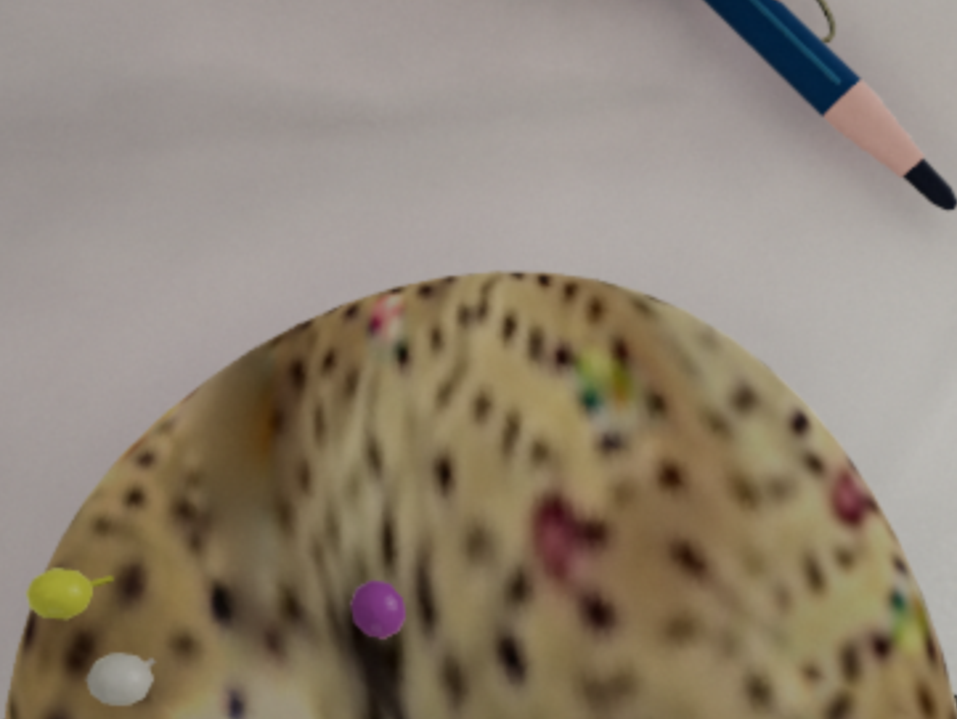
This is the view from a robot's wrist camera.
The blue pencil within 70 mm of the fingers' ends? Return a boolean.
=> False
